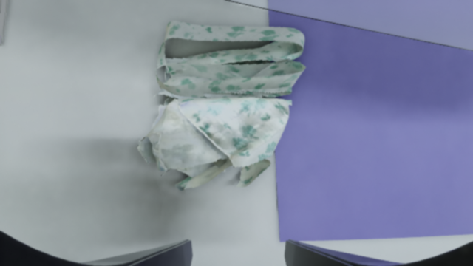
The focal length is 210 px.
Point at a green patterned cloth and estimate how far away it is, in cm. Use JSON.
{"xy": [229, 107], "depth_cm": 19.4}
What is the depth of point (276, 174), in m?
0.259
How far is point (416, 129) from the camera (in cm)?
24.8
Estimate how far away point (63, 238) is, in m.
0.273
